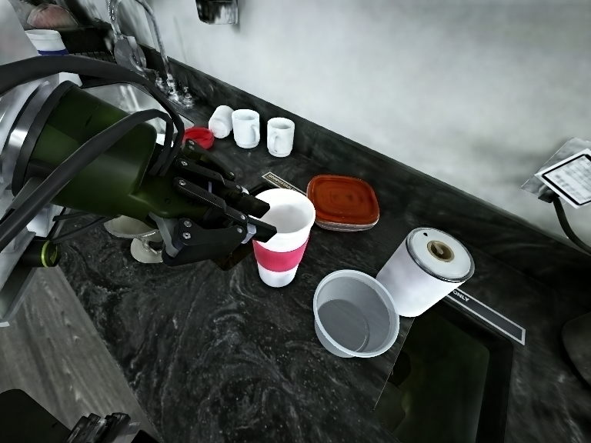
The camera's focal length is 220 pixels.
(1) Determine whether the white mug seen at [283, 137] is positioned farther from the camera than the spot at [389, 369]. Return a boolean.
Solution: True
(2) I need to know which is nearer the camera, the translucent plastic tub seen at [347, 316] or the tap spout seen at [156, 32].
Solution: The closer one is the translucent plastic tub.
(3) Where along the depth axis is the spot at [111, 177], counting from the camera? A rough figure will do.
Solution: Looks like 0.13 m.
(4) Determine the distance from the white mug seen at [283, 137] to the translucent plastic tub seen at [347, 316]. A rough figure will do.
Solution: Best guess: 0.48 m.
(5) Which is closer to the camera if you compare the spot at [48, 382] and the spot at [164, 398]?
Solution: The spot at [164, 398] sits closer.
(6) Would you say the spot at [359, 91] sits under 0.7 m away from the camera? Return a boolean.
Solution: True
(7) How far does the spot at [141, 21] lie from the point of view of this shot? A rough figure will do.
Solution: Close to 0.91 m.
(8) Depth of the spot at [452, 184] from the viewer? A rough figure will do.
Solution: 0.49 m.
